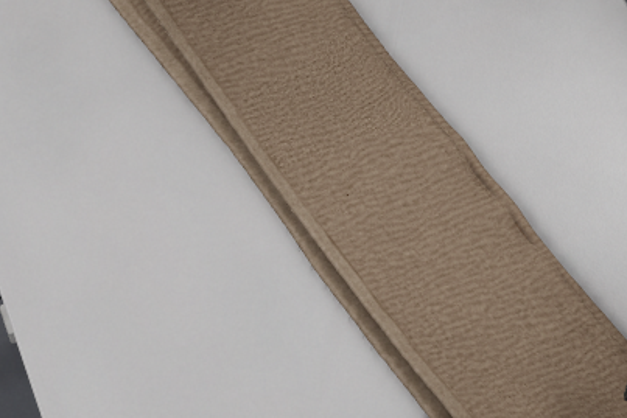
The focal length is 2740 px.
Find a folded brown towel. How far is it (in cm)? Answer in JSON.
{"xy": [349, 201], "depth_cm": 229.5}
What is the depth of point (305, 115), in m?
2.35
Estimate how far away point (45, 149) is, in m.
2.38
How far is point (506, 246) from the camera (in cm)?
225.4
